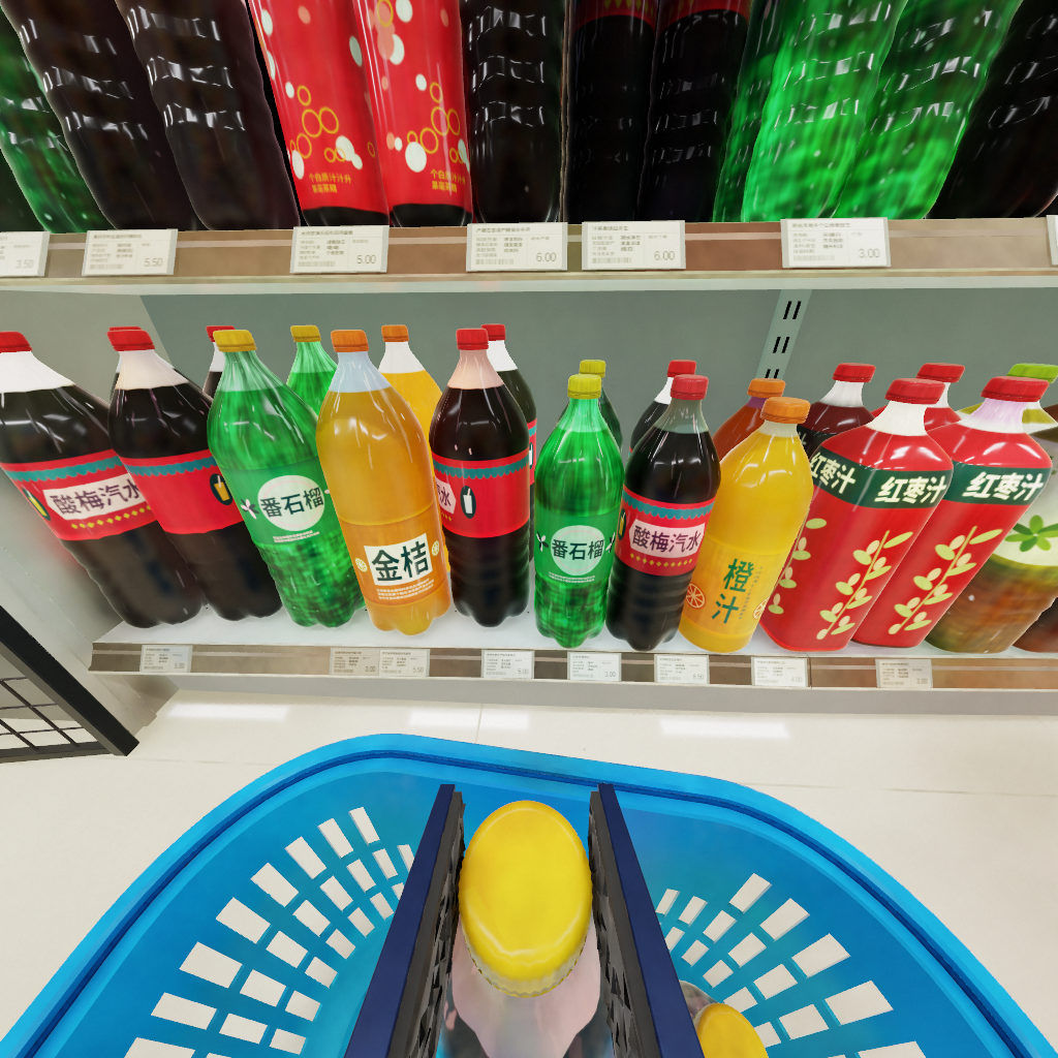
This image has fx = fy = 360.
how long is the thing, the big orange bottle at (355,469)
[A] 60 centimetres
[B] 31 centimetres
B
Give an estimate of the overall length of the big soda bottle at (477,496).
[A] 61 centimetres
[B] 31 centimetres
B
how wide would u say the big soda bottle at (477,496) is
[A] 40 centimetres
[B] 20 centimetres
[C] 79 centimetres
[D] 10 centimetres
D
